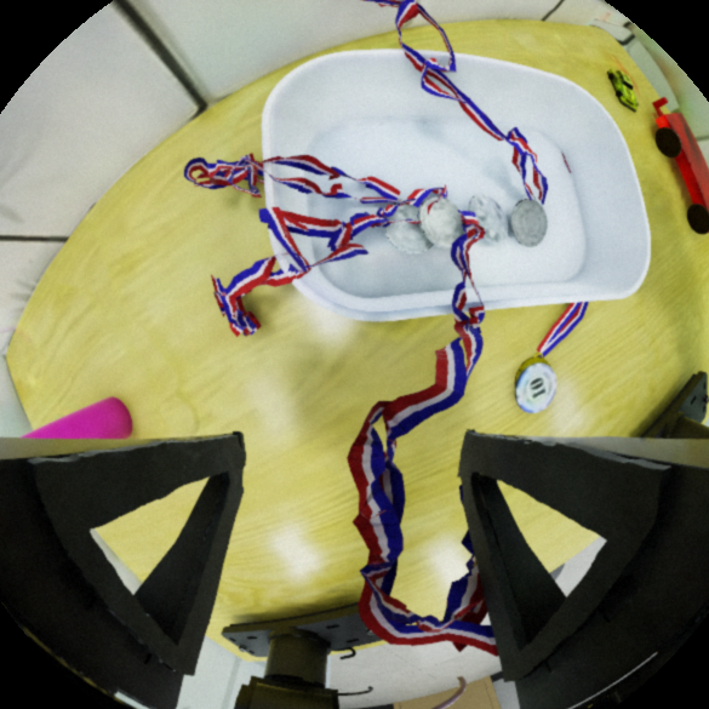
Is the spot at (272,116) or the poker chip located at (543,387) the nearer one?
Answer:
Should be the spot at (272,116).
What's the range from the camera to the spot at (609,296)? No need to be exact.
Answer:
Close to 5 in.
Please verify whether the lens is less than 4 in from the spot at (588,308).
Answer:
nope
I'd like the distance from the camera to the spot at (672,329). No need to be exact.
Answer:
8 in or so.
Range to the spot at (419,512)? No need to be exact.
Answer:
9 in or so.
